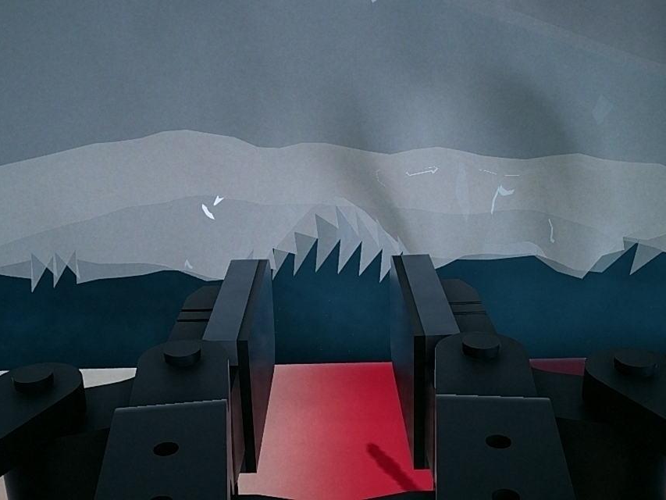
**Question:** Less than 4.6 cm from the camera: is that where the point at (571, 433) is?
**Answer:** No

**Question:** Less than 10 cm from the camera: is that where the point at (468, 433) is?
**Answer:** Yes

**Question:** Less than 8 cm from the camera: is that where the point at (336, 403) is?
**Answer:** No

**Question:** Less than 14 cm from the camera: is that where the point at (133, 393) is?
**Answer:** Yes

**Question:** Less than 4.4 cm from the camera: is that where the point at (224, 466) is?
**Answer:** No

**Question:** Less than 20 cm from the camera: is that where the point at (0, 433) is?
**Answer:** Yes

